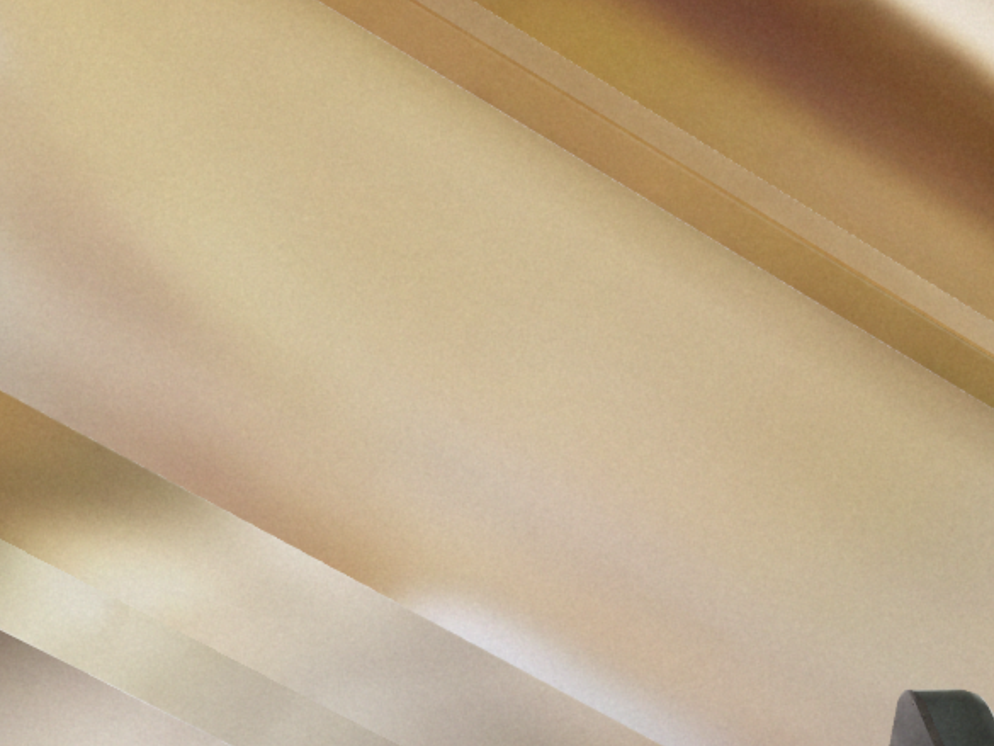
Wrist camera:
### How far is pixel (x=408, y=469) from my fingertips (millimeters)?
I'd put it at 278 millimeters.

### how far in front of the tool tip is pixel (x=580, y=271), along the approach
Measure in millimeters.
Something like 239 millimeters.

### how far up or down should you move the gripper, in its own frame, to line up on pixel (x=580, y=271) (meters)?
Move 0.066 meters down.

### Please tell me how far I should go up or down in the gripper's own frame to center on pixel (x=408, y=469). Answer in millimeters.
You'd move 124 millimeters down.

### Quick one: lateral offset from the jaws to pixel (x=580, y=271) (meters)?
Roughly 0.047 meters right for pixel (x=580, y=271).

